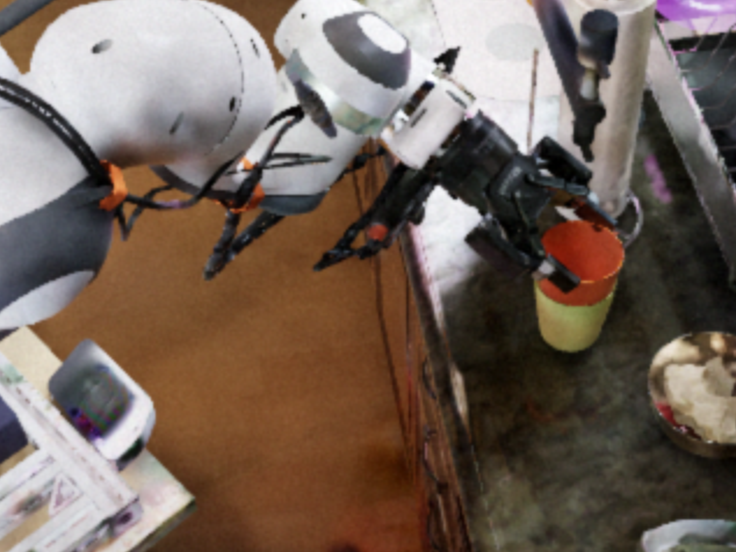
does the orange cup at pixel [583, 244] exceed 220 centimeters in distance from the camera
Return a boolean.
False
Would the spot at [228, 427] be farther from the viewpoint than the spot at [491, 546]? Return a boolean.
True
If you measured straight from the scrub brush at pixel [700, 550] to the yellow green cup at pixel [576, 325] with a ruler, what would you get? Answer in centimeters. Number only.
23.5
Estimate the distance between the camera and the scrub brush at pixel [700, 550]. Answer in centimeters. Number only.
105.8
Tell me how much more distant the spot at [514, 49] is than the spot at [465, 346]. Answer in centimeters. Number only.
61.9
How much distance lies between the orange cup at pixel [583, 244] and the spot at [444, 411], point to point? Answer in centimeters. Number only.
20.6
